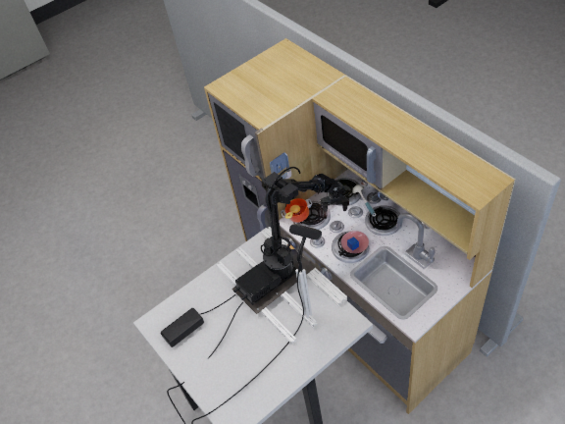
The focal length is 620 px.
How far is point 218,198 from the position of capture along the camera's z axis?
3248 mm

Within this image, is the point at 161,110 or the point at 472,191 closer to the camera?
the point at 472,191

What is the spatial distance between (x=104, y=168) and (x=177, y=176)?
429mm

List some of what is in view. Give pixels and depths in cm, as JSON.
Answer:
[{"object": "orange pot", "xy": [305, 212], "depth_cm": 225.7}, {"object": "black box", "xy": [187, 322], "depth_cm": 198.5}, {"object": "pink plate", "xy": [362, 247], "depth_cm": 217.3}, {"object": "microwave", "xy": [367, 152], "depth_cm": 193.1}, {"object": "freezer door", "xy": [245, 150], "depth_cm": 207.7}]

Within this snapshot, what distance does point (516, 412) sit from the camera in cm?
236.4

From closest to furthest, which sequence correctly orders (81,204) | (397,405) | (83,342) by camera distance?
(397,405), (83,342), (81,204)

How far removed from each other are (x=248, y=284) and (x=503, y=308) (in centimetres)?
100.6

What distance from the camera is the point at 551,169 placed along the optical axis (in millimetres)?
3112

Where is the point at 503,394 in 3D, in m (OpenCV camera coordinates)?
(0.869, 0.715, 2.416)

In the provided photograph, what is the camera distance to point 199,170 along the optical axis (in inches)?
133.68

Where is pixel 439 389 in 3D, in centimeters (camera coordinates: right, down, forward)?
(62.7, 70.5, 246.1)

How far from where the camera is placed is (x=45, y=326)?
2876mm

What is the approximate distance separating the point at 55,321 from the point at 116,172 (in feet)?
3.031

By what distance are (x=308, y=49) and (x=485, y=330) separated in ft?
4.369

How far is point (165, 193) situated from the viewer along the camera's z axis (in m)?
3.314

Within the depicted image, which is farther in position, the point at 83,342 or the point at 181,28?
the point at 181,28

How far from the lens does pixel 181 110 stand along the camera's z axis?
146.83 inches

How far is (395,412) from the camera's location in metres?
2.424
